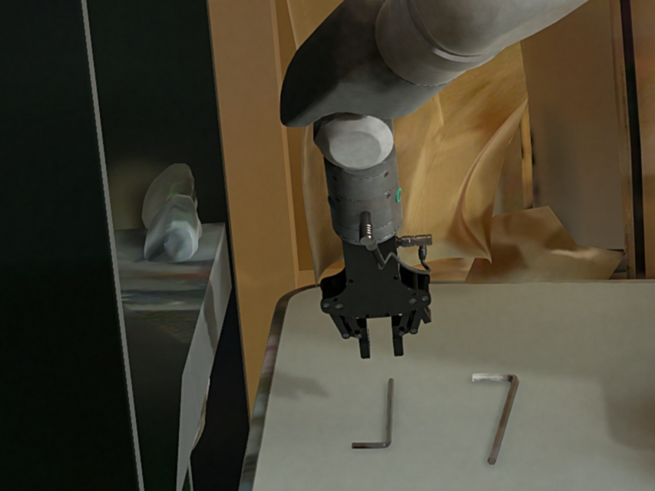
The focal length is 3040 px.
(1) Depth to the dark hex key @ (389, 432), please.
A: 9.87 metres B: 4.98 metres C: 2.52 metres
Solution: C
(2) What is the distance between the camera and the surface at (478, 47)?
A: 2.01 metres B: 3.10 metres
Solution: A
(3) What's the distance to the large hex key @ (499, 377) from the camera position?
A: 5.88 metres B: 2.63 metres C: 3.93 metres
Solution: B
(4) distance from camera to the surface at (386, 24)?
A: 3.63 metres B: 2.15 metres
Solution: B
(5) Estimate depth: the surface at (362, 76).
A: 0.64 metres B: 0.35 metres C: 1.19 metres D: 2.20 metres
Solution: D
